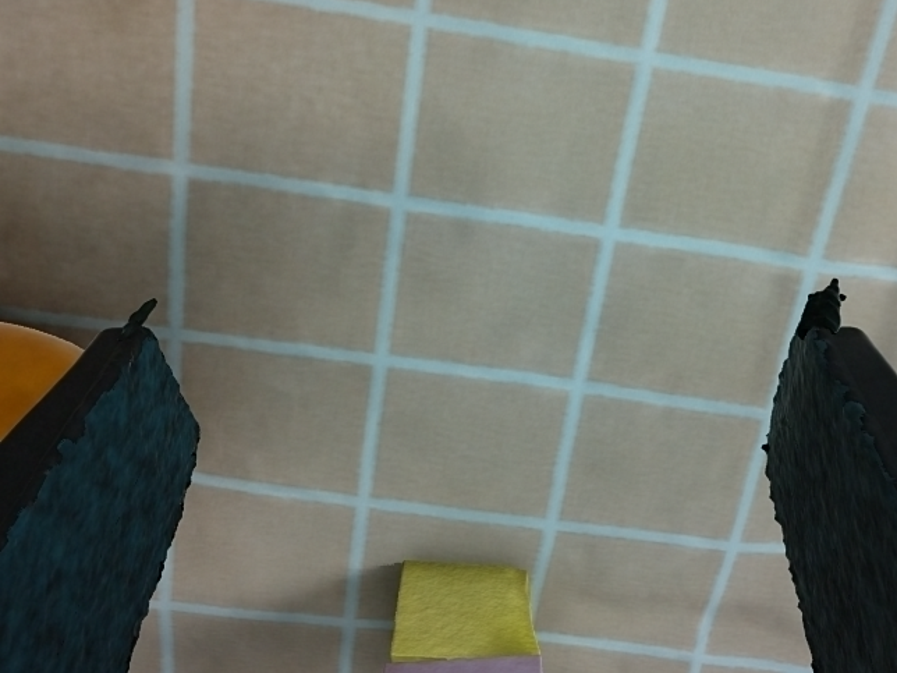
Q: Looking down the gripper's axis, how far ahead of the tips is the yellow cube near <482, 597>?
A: Around 3.2 centimeters to go.
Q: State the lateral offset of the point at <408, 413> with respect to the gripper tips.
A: Looks like 2.5 centimeters left.
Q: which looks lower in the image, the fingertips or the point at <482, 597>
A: In the image, the point at <482, 597> appears lower than the fingertips.
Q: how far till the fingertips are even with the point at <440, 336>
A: Looks like 7.2 centimeters.
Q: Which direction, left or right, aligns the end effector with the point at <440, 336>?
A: For the point at <440, 336>, it's left.
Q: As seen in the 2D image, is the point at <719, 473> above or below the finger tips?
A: The point at <719, 473> appears below the finger tips in the 2D image.
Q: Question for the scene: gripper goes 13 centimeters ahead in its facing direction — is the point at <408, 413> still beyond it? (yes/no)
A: no
